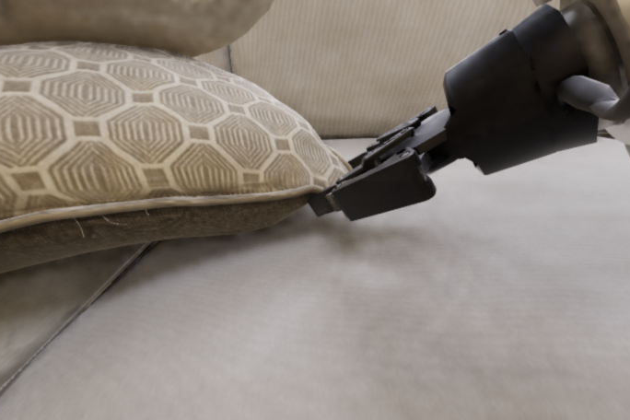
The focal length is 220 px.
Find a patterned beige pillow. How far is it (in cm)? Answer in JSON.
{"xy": [75, 157], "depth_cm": 13.4}
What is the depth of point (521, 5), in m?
0.413
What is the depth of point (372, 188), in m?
0.135
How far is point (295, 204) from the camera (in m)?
0.202
